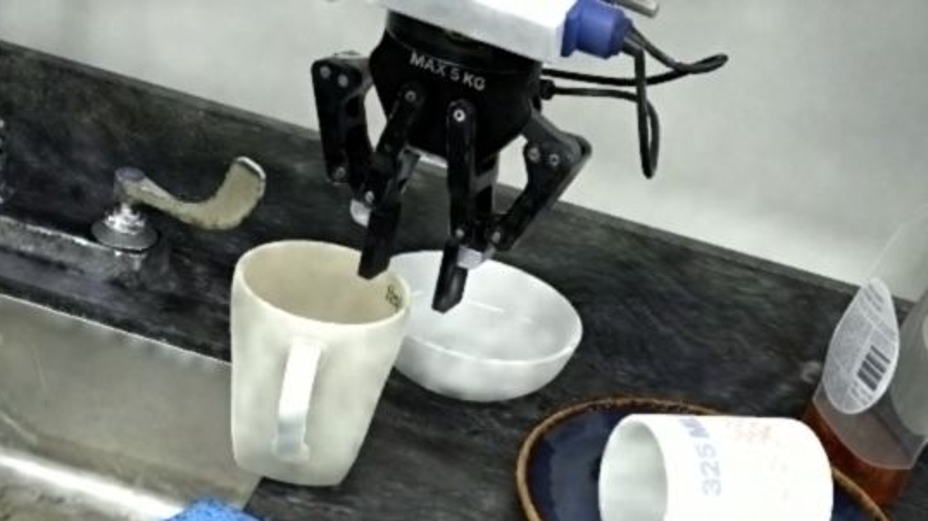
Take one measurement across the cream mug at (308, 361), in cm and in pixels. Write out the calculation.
True size ≈ 13.3 cm
Edges: (284, 482), (332, 243)
Size in pixels = √((332 - 284)² + (482 - 243)²) = 244 px
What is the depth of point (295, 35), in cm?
84.7
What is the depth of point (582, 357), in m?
0.904
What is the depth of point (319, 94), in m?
0.620
